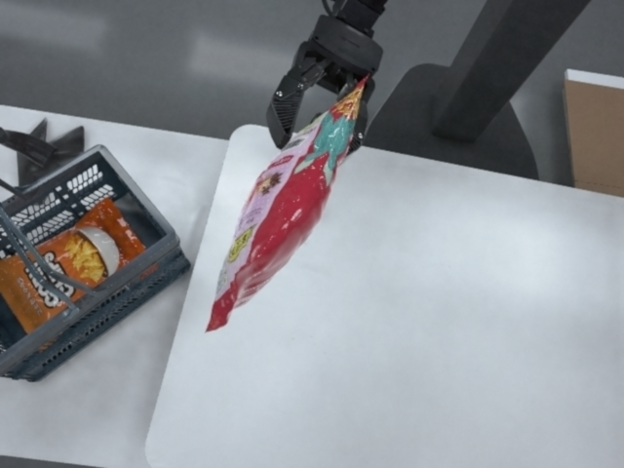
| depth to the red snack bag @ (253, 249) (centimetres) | 33.4 |
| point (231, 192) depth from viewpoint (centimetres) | 82.3 |
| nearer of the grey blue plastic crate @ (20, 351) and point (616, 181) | grey blue plastic crate @ (20, 351) |
